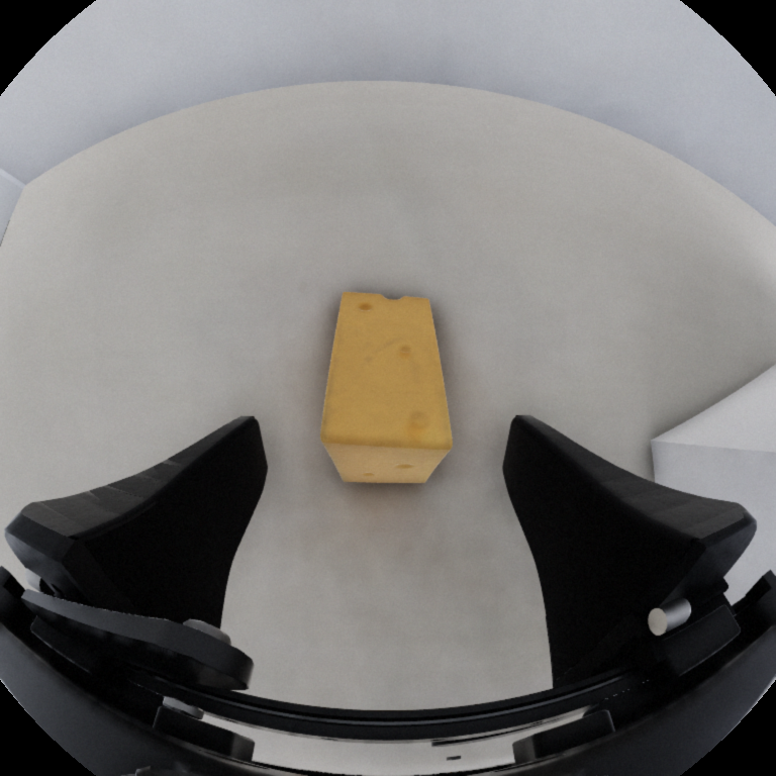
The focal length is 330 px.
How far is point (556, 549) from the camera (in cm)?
6.3
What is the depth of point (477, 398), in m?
0.13
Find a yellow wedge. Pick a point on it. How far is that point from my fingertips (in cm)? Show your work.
Where the fingertips would meet: pixel (384, 444), depth ≈ 9.7 cm
Yellow wedge: pixel (396, 381), depth ≈ 9.5 cm
Forward = object depth - fingertip depth = 9.5 - 9.7 = -0.2 cm
Right of the fingertips ≈ 0.3 cm
Down from the fingertips ≈ -1.8 cm
Distance = √(forward² + right² + down²) = √((-0.2)² + 0.3² + (-1.8)²) = 1.8 cm
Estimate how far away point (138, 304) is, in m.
0.13
